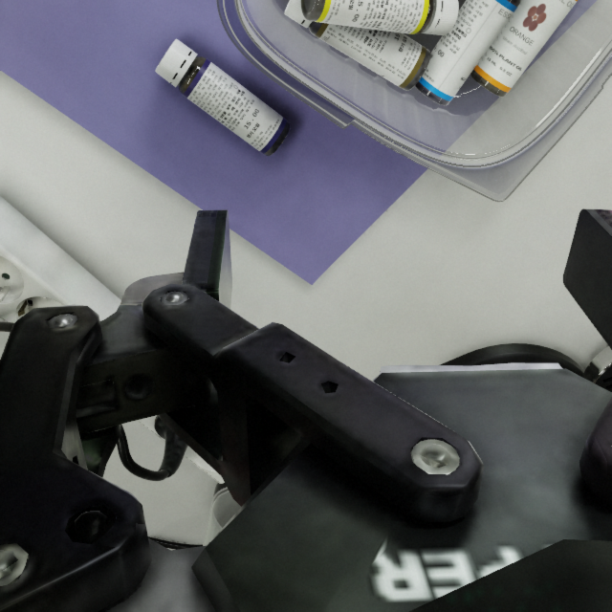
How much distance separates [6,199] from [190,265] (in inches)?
13.66

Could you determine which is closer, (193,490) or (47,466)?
(47,466)

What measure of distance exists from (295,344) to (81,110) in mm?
340

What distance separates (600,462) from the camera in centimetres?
8.0

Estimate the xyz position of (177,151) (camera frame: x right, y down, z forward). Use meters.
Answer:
(-0.079, -0.095, 0.400)

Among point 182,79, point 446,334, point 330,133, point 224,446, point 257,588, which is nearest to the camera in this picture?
point 257,588

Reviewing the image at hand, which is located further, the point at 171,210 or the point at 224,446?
the point at 171,210

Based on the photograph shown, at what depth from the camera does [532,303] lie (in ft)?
1.509

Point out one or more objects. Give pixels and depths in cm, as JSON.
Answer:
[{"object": "black power cable", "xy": [120, 448], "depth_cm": 38.6}, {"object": "white bottle", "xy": [258, 124], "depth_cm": 36.4}]

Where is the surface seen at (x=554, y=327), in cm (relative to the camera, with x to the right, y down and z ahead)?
(18.0, 1.6, 47.1)

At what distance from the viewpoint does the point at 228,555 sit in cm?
7.5

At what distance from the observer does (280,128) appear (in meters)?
0.368

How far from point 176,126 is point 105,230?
0.093 meters

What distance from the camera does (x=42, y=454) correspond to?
8.5cm

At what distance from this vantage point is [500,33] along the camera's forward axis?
0.337 metres

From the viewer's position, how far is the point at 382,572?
0.073 m

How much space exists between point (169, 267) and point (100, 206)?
0.061 meters

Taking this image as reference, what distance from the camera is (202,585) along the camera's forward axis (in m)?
0.078
